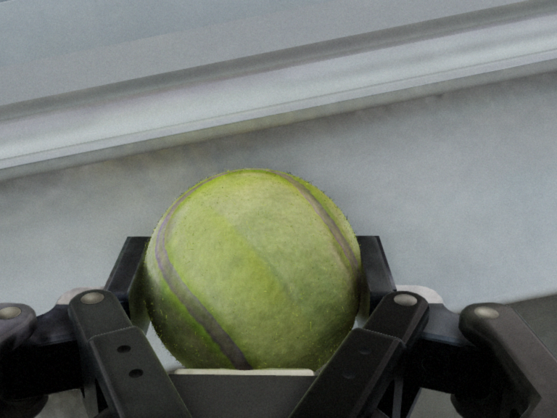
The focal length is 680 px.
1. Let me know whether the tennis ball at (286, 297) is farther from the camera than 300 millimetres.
no
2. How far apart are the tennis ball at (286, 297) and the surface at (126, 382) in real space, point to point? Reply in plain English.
The direct distance between the tennis ball at (286, 297) and the surface at (126, 382) works out to 53 millimetres.
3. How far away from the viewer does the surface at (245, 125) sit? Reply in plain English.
Measured from the camera, the surface at (245, 125) is 224 millimetres away.
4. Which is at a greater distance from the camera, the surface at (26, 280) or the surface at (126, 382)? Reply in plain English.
Of the surface at (26, 280) and the surface at (126, 382), the one with the larger depth is the surface at (26, 280).
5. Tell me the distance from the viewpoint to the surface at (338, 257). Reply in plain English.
The distance between the lens and the surface at (338, 257) is 181 millimetres.
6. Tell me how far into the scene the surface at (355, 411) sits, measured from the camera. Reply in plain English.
The distance between the camera and the surface at (355, 411) comes out to 123 millimetres.
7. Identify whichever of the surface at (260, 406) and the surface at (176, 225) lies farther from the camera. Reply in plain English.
Out of the surface at (260, 406) and the surface at (176, 225), the one further from the camera is the surface at (176, 225).
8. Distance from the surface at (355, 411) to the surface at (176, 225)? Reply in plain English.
The 3D distance between the surface at (176, 225) and the surface at (355, 411) comes to 79 millimetres.
